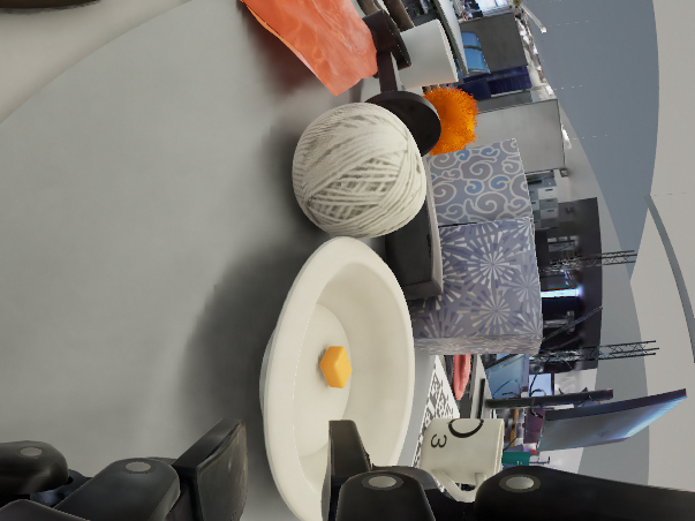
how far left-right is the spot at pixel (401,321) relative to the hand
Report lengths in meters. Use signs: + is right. 0.060
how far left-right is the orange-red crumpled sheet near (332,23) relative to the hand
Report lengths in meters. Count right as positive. 0.015
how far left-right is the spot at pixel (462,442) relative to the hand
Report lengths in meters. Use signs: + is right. 0.167
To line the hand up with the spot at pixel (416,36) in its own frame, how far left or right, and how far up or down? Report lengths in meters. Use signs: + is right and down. (0.121, -0.375)
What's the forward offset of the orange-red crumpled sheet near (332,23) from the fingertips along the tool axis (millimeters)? 95
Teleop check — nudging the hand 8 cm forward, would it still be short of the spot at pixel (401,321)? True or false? True.
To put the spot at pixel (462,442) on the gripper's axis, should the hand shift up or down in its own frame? down
